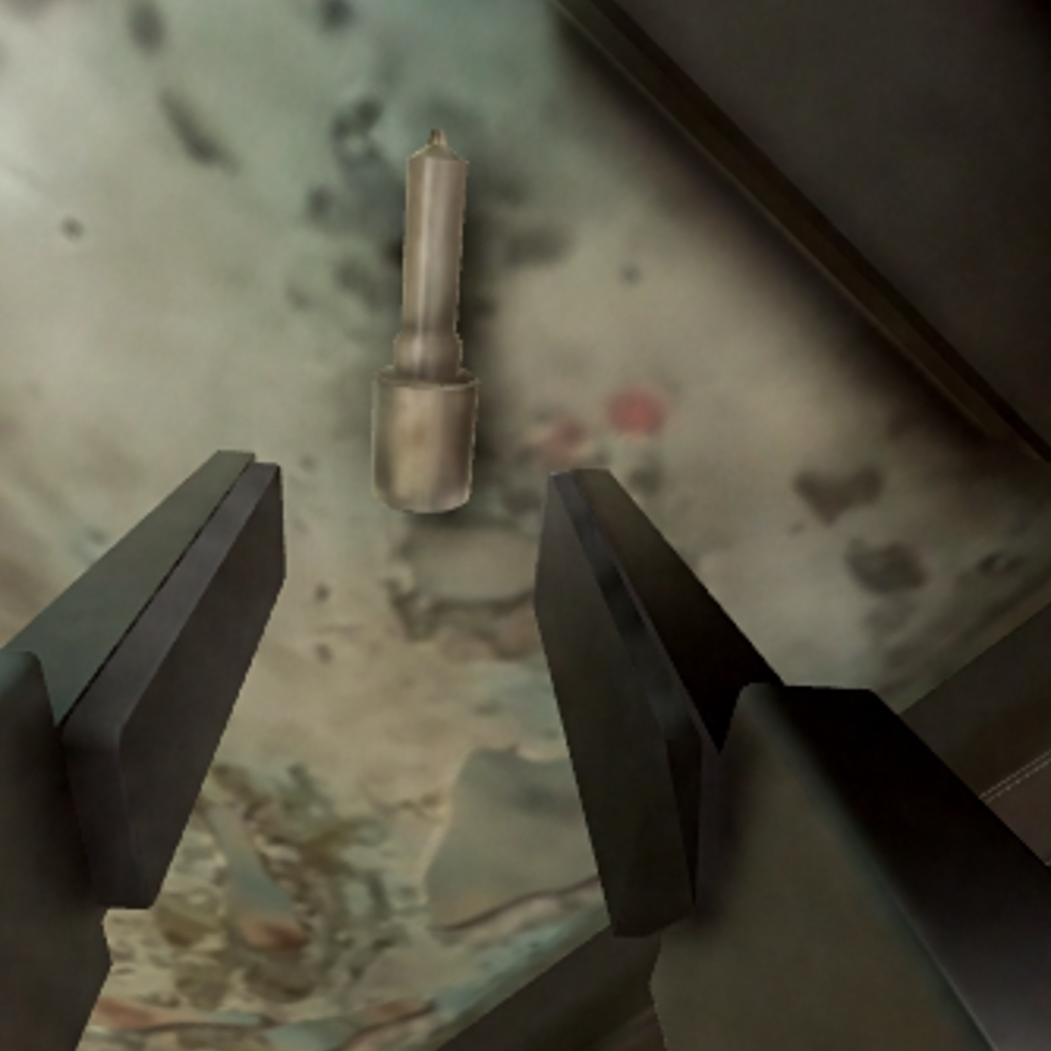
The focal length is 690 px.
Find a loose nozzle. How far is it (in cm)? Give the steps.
Location: (432, 432)
Endpoints: (419, 512), (440, 129)
Size in the image = √((440 - 419)² + (512 - 129)²) = 384 px
True size ≈ 4.5 cm
Depth = focal length · true size / size in the image = 690 · 4.5 / 384 = 8.1 cm
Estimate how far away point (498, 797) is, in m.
0.133
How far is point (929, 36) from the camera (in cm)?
7.2
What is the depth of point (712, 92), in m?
0.074
